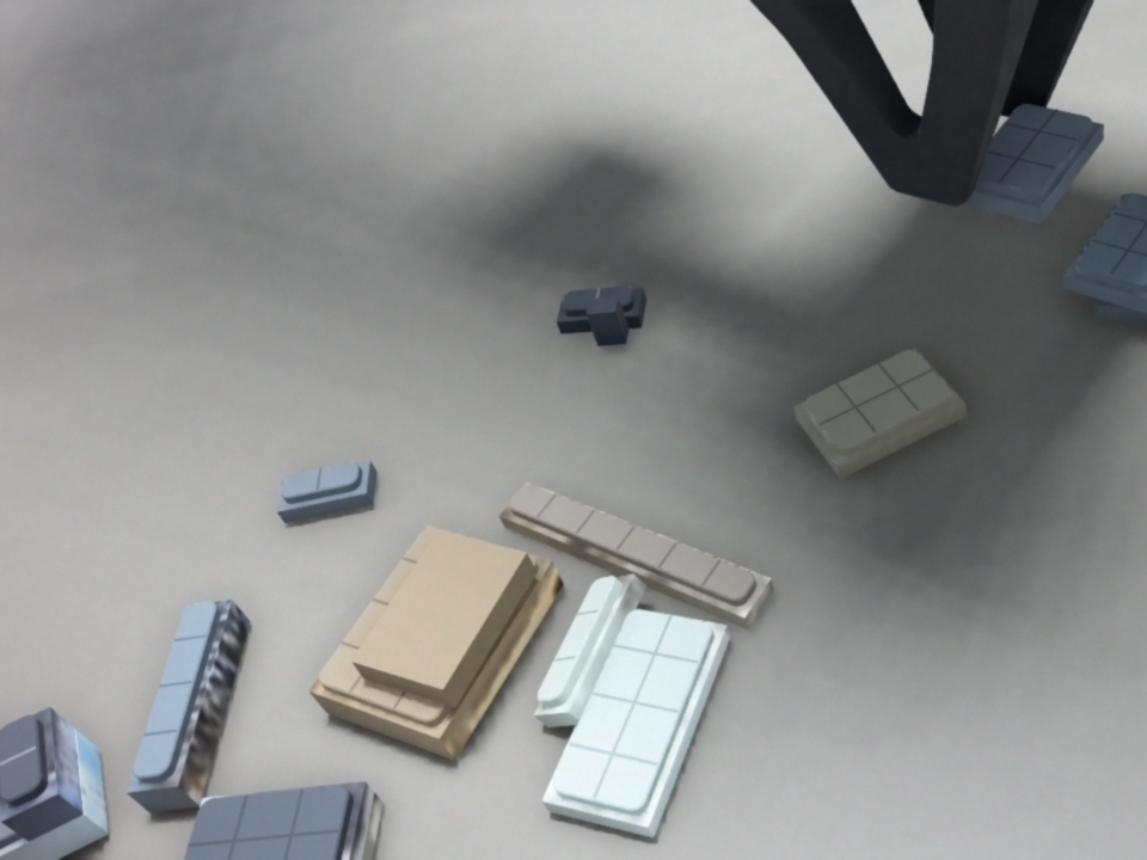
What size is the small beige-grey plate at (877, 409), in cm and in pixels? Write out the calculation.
Physical span: about 2.4 cm
Opposite edges: (814, 443), (943, 379)
Apparent span = sqrt((943 - 814)^2 + (443 - 379)^2) = 144 px
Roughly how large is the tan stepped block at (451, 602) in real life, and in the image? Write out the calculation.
Physical span: about 2.5 cm
Opposite edges: (399, 690), (488, 542)
Apparent span = sqrt((488 - 399)^2 + (690 - 542)^2) = 173 px
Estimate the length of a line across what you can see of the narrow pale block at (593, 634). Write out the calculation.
Physical span: about 2.5 cm
Opposite edges: (547, 727), (624, 575)
Apparent span = sqrt((624 - 547)^2 + (727 - 575)^2) = 170 px
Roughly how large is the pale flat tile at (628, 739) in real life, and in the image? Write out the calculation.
Physical span: about 3.1 cm
Opposite edges: (596, 823), (676, 615)
Apparent span = sqrt((676 - 596)^2 + (823 - 615)^2) = 223 px
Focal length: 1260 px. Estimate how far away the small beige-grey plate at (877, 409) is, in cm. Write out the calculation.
Depth = focal length * physical span / apparent span = 1260 * 2.4 / 144 = 21.0 cm
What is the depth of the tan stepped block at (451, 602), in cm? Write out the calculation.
Depth = focal length * physical span / apparent span = 1260 * 2.5 / 173 = 18.2 cm
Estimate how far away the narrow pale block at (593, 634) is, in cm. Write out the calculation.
Depth = focal length * physical span / apparent span = 1260 * 2.5 / 170 = 18.5 cm
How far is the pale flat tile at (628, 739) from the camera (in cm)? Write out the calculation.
Depth = focal length * physical span / apparent span = 1260 * 3.1 / 223 = 17.5 cm
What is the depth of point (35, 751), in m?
0.174
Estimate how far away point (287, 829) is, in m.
0.166
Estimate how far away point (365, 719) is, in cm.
18.2
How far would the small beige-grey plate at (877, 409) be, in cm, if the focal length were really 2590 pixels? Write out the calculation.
Depth = focal length * physical span / apparent span = 2590 * 2.4 / 144 = 43.2 cm
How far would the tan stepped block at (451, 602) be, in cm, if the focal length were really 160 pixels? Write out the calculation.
Depth = focal length * physical span / apparent span = 160 * 2.5 / 173 = 2.3 cm
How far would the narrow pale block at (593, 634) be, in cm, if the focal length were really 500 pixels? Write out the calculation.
Depth = focal length * physical span / apparent span = 500 * 2.5 / 170 = 7.4 cm
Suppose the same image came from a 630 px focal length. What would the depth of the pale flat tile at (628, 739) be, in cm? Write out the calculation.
Depth = focal length * physical span / apparent span = 630 * 3.1 / 223 = 8.8 cm
